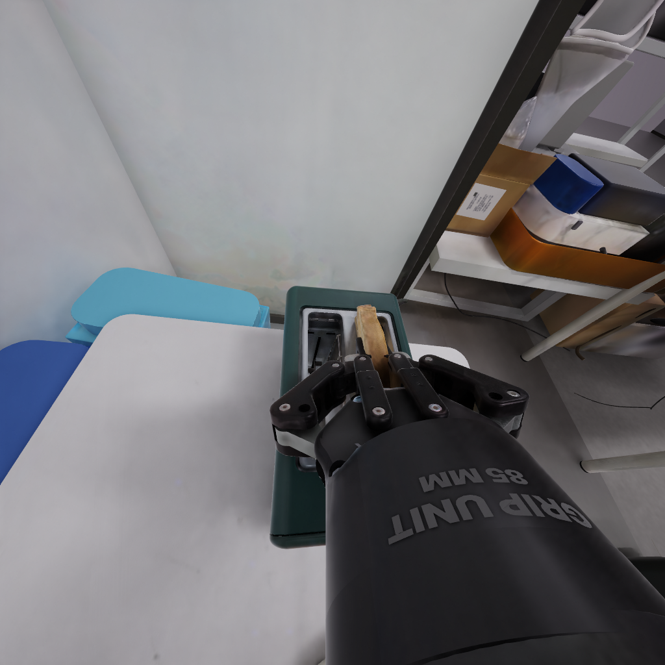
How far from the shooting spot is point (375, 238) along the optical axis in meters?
0.71

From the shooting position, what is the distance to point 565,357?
123.3cm

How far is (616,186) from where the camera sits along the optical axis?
59.8cm

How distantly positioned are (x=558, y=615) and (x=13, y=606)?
41.4 centimetres

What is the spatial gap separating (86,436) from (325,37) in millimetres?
682

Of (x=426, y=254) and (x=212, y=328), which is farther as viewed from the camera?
(x=426, y=254)

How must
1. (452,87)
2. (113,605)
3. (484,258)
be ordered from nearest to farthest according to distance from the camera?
(113,605)
(452,87)
(484,258)

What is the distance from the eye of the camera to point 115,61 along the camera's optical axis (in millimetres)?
428

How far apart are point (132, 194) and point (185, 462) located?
671 mm

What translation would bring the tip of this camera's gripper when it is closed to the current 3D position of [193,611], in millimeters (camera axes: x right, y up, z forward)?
(-164, -250, 21)

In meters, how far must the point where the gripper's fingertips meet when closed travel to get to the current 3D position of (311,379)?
0.08

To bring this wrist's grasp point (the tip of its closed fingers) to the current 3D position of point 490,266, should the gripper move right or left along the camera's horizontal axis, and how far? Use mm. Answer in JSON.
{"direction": "right", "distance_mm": 467}

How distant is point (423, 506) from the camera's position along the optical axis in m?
0.05

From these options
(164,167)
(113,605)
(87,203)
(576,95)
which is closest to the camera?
(113,605)

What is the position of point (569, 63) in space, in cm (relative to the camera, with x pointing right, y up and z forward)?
(91.5, 103.8, 93.8)

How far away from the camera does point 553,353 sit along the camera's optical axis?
1234mm

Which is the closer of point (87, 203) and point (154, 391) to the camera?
point (154, 391)

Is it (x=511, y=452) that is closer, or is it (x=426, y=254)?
(x=511, y=452)

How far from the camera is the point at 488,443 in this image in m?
0.07

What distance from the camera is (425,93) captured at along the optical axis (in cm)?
45.4

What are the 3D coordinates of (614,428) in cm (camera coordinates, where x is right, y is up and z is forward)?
(121.2, -41.5, 104.7)

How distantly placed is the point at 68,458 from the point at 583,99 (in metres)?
2.14

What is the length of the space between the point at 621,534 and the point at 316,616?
121.7 centimetres

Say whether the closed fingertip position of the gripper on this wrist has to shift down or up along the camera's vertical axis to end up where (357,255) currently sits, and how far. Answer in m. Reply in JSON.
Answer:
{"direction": "up", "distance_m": 0.256}

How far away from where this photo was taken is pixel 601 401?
111.7 centimetres

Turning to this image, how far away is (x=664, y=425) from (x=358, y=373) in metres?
1.82

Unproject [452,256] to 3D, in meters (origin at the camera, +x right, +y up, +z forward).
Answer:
(0.377, 0.240, 0.764)
